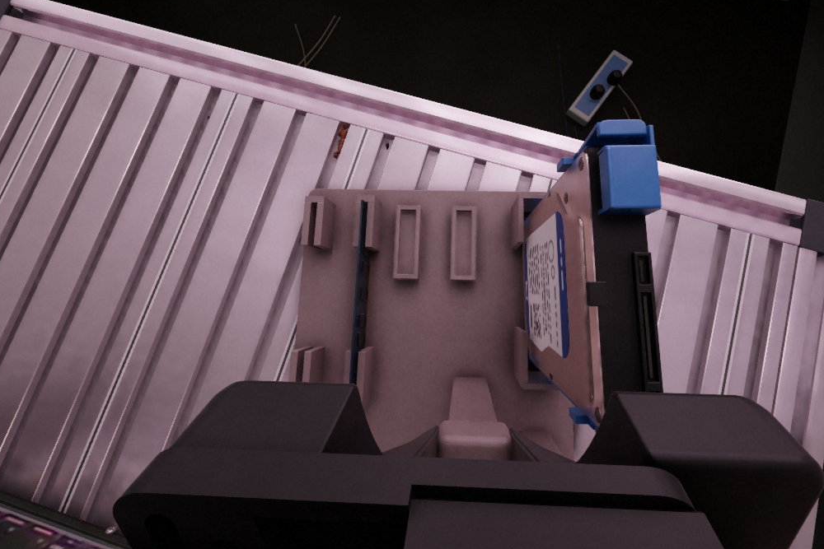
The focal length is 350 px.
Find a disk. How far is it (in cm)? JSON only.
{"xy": [578, 344], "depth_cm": 13.7}
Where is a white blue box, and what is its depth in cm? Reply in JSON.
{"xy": [603, 78], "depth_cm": 111.7}
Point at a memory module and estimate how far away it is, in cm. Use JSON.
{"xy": [358, 333], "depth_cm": 24.6}
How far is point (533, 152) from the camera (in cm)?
30.5
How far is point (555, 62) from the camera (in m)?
1.169
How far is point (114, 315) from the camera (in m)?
0.283
